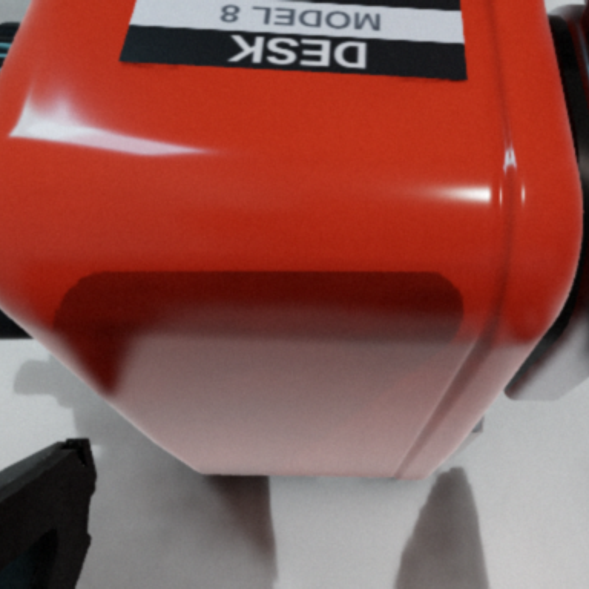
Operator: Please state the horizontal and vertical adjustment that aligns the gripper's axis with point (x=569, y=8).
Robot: right 0.030 m, up 0.071 m
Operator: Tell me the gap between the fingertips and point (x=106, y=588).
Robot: approximately 0.084 m
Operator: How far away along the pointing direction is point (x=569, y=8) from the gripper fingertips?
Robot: approximately 0.010 m
